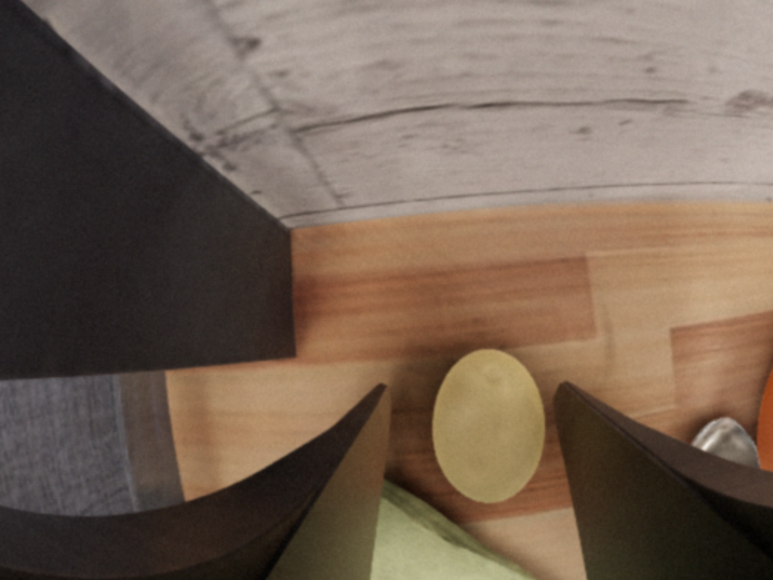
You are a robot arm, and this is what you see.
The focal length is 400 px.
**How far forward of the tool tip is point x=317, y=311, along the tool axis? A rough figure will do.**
Roughly 1 inch ahead of the tips.

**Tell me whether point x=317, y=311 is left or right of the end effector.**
Left, judging by the image.

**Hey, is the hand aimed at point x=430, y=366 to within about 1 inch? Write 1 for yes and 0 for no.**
1

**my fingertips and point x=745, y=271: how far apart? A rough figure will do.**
The gap is 5 inches.

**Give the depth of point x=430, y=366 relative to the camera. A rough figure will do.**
5 inches from the camera.

